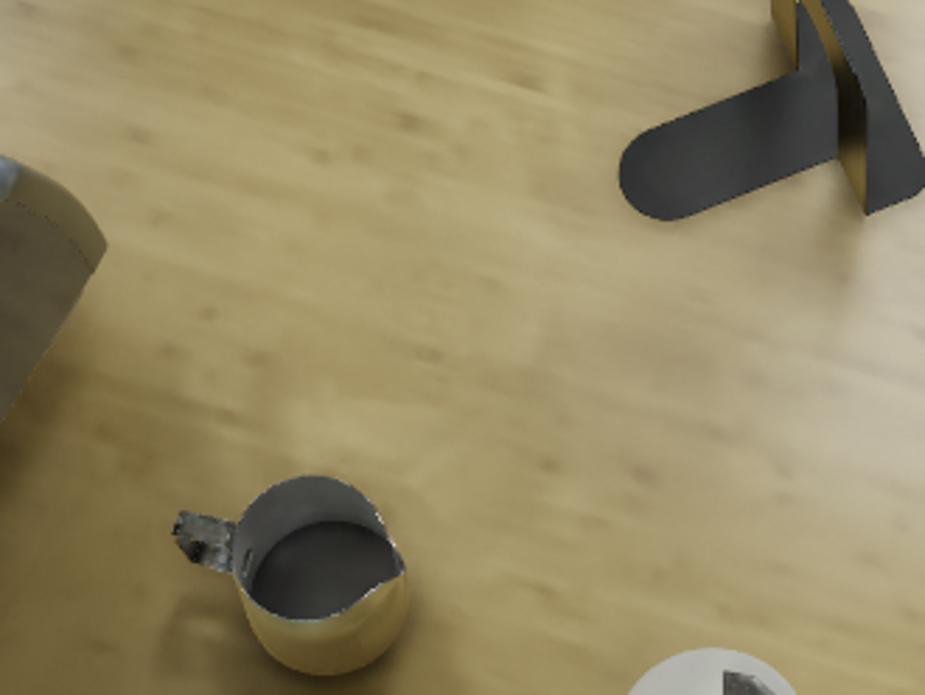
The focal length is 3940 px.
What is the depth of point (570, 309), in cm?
191.9
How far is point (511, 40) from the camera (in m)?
1.98
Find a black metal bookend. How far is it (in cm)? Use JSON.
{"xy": [727, 152], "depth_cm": 195.2}
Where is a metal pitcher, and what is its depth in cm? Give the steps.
Location: (292, 539)
Edge pixels: (247, 612), (372, 502)
Apparent span = √((372 − 247)² + (612 − 502)²) = 167 px
Actual span ≈ 7.6 cm
Distance = focal length × actual span / apparent span = 3940 × 7.6 / 167 = 179.3 cm
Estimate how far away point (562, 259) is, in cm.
193.0
